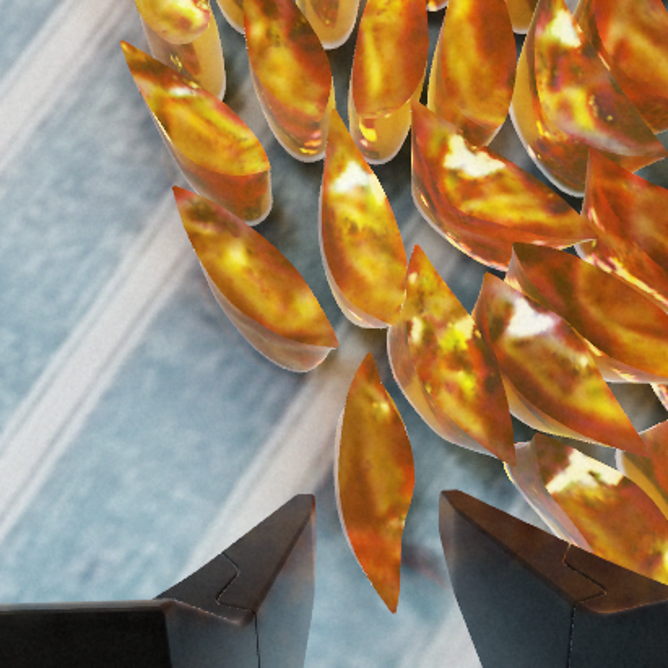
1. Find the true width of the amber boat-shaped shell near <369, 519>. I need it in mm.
21 mm
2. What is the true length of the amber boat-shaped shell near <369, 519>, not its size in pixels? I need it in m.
0.057 m
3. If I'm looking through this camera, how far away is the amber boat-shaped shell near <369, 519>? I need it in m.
0.129 m
